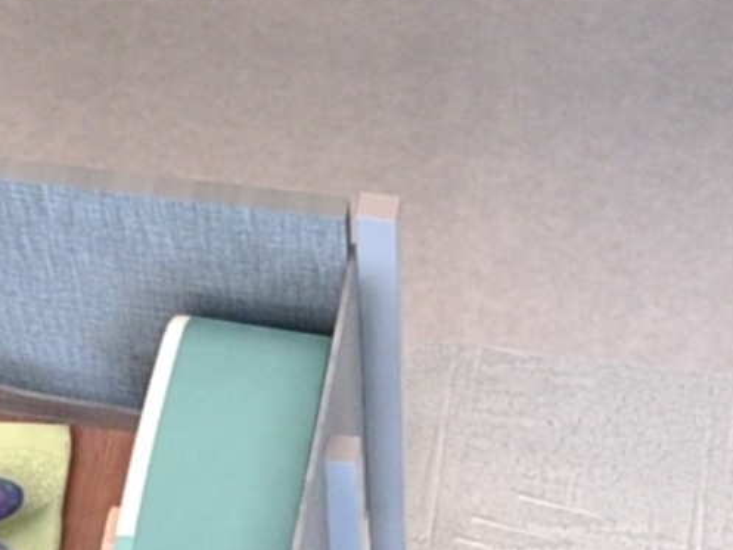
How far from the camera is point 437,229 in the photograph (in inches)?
108.12

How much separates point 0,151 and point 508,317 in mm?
545

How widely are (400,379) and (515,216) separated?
102.0 centimetres

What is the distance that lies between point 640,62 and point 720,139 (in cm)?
12.5

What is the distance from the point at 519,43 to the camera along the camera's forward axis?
288.1 cm

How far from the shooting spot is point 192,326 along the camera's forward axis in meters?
1.682

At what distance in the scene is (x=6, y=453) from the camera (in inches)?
70.80

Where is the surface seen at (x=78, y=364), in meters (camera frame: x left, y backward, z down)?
(0.184, -1.788, 0.058)

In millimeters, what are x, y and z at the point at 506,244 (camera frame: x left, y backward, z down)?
(-137, -2734, -30)

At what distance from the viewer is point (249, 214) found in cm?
162.4

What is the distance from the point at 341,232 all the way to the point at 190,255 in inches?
3.98

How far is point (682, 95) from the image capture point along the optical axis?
2837 millimetres

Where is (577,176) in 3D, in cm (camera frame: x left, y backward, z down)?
(-21.0, -278.0, -9.8)

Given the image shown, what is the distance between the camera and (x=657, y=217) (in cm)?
274.8

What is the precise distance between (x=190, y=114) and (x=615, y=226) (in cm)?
44.8

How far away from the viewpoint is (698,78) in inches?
112.14

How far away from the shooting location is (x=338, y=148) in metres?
2.807

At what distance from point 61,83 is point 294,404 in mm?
1278
